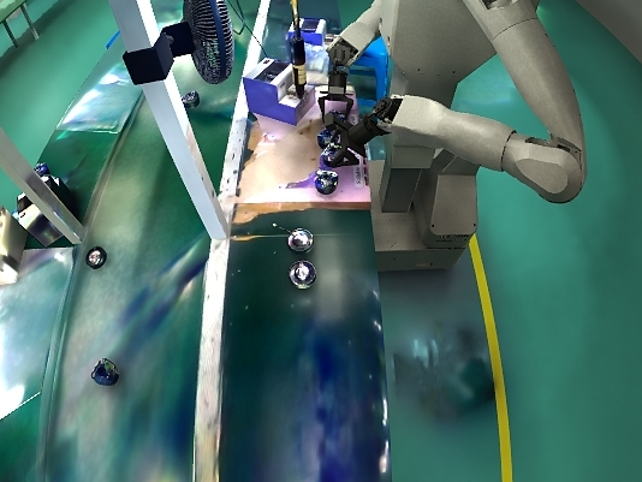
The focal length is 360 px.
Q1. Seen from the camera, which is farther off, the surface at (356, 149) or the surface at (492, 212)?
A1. the surface at (492, 212)

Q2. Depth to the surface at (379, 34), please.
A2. 43.0 inches

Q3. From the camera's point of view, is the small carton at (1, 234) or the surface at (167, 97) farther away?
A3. the small carton at (1, 234)

